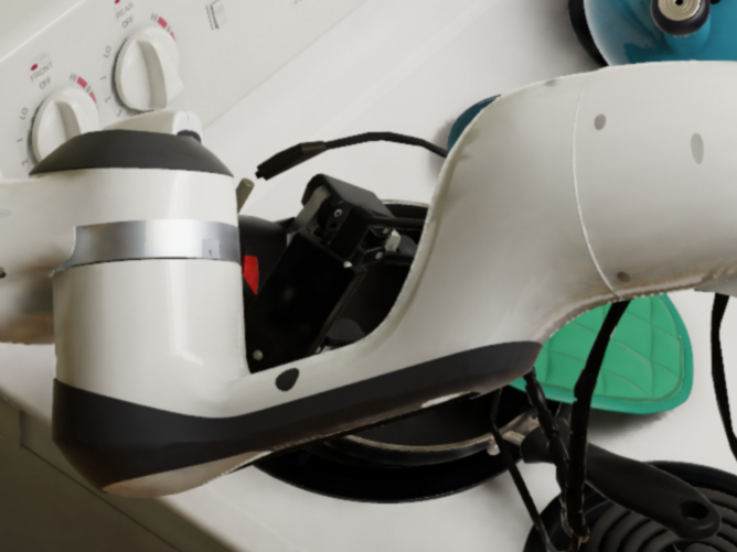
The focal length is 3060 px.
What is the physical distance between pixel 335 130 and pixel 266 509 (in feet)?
1.110

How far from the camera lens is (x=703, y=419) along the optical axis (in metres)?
1.930

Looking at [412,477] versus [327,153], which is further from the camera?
[327,153]

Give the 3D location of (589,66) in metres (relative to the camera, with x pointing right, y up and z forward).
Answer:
(0.156, 0.148, 2.152)

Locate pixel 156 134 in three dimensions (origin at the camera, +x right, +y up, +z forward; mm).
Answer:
(-107, 71, 1546)

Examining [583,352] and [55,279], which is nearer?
[55,279]

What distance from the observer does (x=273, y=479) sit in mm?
1867

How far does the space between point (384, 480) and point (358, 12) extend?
1.302 feet

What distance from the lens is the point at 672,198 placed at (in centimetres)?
138.6

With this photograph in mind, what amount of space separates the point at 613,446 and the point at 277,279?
356 millimetres

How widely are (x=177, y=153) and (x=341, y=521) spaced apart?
38.6cm

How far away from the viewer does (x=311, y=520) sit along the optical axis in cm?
184.7

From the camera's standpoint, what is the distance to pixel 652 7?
200.4cm

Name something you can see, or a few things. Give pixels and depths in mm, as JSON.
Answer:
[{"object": "stove knob", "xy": [139, 69], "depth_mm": 1828}]

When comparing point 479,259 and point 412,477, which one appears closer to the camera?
point 479,259

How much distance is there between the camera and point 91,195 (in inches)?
60.12

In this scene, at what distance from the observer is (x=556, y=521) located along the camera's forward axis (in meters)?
1.857

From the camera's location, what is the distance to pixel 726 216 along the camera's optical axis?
1383 mm
